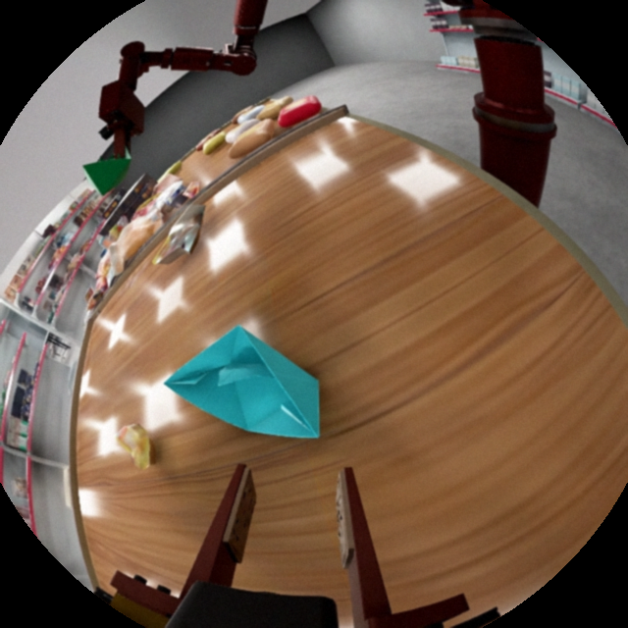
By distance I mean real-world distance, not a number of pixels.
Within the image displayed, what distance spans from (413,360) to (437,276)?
0.081 m

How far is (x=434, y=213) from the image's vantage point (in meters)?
0.232

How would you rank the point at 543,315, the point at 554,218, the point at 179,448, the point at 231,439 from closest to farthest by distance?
the point at 543,315, the point at 231,439, the point at 179,448, the point at 554,218

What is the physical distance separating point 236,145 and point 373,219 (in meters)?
0.552

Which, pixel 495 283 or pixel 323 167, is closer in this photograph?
pixel 495 283

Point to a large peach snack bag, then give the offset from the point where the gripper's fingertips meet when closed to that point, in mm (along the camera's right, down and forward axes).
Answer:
(133, 239), offset (-554, -308, 508)

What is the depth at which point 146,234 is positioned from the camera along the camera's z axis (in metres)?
0.592

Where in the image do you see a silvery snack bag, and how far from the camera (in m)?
(178,244), 0.407 m

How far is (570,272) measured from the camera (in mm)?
136

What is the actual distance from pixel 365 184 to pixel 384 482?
340 millimetres

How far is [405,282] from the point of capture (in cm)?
21.3

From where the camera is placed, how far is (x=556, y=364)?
0.394 ft

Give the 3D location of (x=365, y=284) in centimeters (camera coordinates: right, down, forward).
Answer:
(4.9, -2.9, 23.1)

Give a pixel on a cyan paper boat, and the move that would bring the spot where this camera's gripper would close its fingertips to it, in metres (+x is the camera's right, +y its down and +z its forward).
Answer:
(255,390), offset (-0.048, -0.003, 0.136)

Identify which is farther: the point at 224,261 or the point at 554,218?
the point at 554,218

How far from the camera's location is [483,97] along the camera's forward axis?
199 millimetres

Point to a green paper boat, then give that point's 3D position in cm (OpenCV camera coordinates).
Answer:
[108, 181], at (-32.2, -20.8, 24.8)

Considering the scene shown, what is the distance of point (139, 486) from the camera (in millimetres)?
239

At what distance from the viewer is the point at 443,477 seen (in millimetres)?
130

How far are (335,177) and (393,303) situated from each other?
0.247 meters

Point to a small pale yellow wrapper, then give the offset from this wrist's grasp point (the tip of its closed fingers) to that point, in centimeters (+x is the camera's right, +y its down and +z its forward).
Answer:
[142,451], offset (-20.4, 9.4, 12.7)

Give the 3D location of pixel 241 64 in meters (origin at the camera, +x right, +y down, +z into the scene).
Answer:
(-0.177, -0.614, 0.359)
